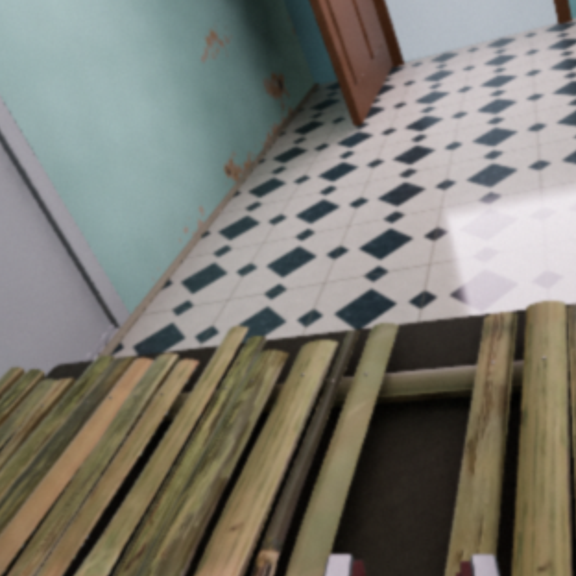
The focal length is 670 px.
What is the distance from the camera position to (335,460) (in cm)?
53.5

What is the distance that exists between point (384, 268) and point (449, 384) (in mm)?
1238

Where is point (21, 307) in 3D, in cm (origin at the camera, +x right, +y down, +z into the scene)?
(-63.4, 3.5, 179.9)

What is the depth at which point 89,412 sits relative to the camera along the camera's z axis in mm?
741

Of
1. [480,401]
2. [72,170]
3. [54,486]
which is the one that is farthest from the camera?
[72,170]

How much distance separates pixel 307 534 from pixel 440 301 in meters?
1.14

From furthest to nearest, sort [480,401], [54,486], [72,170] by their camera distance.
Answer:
[72,170], [54,486], [480,401]

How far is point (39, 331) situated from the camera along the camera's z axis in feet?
6.04

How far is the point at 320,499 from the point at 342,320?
1168mm

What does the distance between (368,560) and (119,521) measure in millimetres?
209

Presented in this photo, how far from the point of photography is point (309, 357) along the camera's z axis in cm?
64.7

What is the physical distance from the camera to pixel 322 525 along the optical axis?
0.49m

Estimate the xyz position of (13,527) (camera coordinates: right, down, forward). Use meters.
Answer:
(-0.217, 0.191, 0.630)

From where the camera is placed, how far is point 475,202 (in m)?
1.89

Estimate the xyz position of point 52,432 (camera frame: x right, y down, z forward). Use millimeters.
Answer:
(-225, 138, 741)

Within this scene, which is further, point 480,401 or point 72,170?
point 72,170

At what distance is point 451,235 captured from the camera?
5.880 feet

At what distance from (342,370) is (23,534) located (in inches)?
11.32

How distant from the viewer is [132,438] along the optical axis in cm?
67.1

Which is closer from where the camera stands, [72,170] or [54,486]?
[54,486]

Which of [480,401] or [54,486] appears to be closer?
[480,401]

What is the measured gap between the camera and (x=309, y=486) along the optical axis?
0.56 m

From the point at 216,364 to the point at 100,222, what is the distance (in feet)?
4.71
